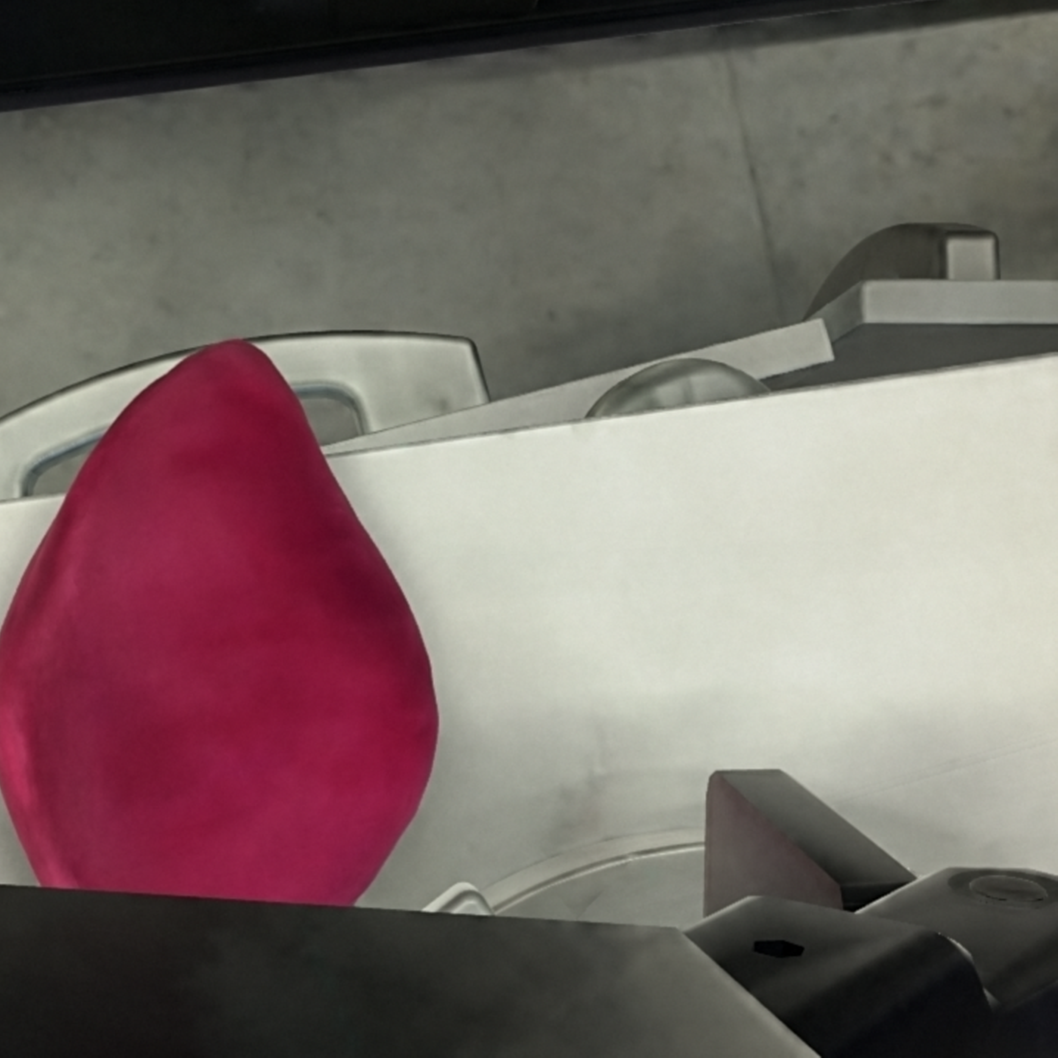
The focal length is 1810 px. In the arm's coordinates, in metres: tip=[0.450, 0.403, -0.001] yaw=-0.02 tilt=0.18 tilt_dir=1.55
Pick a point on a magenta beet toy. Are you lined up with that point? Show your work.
Magenta beet toy: at (239, 653)
Going straight down, the gripper lands at: (208, 808)
Gap right in the picture ≈ 0.004 m
Gap up in the picture ≈ 0.017 m
Picture right, in the arm's axes = (cos(yaw), sin(yaw)) = (cos(-0.02), sin(-0.02)) = (1.000, -0.020)
Picture up, in the arm's axes = (-sin(yaw), cos(yaw)) = (0.020, 1.000)
Move = gap right × picture right + gap up × picture up = 0.004 × (1.000, -0.020) + 0.017 × (0.020, 1.000) = (0.004, 0.017) m
New position = tip + move = (0.450, 0.403) + (0.004, 0.017) = (0.454, 0.420) m
Length of the move = √(0.004² + 0.017²) = 0.017 m
Lined up (within 0.02 m)? 0.017 < 0.02, so yes
